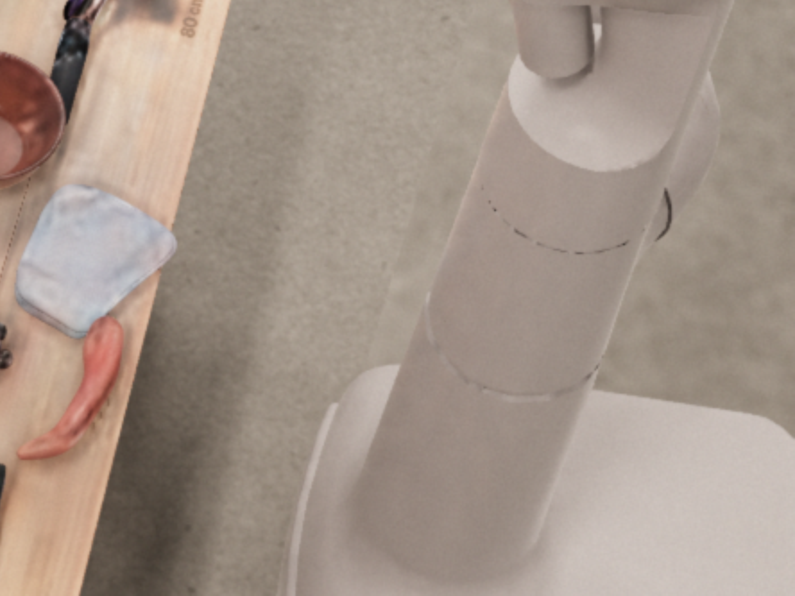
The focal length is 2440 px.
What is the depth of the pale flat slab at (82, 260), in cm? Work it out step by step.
Real span ≈ 11.0 cm
Edge pixels: (32, 231), (132, 290)
Span in the image = sqrt((132 - 32)^2 + (290 - 231)^2) = 116 px
Distance = focal length * real span / span in the image = 2440 * 11.0 / 116 = 231.4 cm
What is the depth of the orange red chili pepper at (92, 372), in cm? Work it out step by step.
Real span ≈ 14.7 cm
Edge pixels: (42, 458), (121, 324)
Span in the image = sqrt((121 - 42)^2 + (458 - 324)^2) = 156 px
Distance = focal length * real span / span in the image = 2440 * 14.7 / 156 = 229.9 cm
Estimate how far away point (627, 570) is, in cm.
234.3
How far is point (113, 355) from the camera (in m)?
2.209
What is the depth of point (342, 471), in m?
2.396
